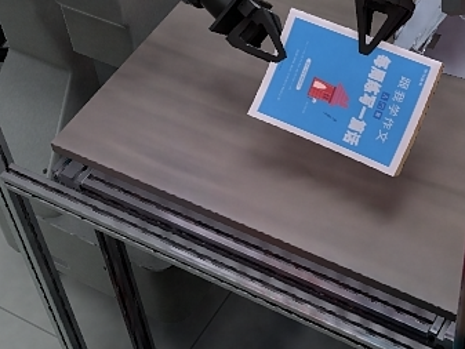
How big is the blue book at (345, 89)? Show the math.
Real span ≈ 21.5 cm
Edge pixels: (278, 62), (422, 121)
Span in the image = √((422 − 278)² + (121 − 62)²) = 156 px
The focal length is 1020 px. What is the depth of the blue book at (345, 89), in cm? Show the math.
Distance = focal length × real span / span in the image = 1020 × 21.5 / 156 = 140.6 cm
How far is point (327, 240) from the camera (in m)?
1.358
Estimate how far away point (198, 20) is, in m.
1.678
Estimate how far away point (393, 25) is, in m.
1.308
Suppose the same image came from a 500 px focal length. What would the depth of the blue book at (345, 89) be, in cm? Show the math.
Distance = focal length × real span / span in the image = 500 × 21.5 / 156 = 68.9 cm
